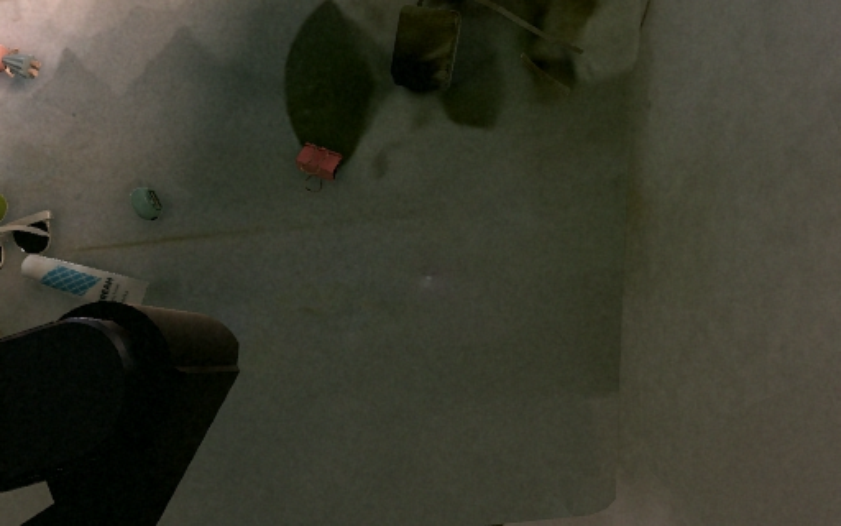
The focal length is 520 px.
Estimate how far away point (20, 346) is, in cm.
29.2
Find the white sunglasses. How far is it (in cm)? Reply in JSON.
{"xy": [40, 230], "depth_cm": 54.6}
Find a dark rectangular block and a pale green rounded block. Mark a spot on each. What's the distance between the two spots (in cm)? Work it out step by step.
Dark rectangular block: pixel (426, 30), depth ≈ 51.7 cm
Pale green rounded block: pixel (145, 196), depth ≈ 54.3 cm
Gap in the image plane ≈ 33.6 cm
Depth gap = 54.3 - 51.7 = 2.6 cm
Total distance = sqrt(gap in the image plane^2 + depth gap^2) = sqrt(33.6^2 + 2.6^2) = 33.7 cm
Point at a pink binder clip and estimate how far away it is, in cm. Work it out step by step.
Position in the image: (312, 160)
Edge pixels: (295, 160), (336, 174)
Apparent span = sqrt((336 - 295)^2 + (174 - 160)^2) = 43 px
Physical span ≈ 4.5 cm
Distance from the camera = focal length * physical span / apparent span = 520 * 4.5 / 43 = 54.4 cm
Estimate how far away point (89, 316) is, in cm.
31.1
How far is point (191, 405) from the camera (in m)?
0.318
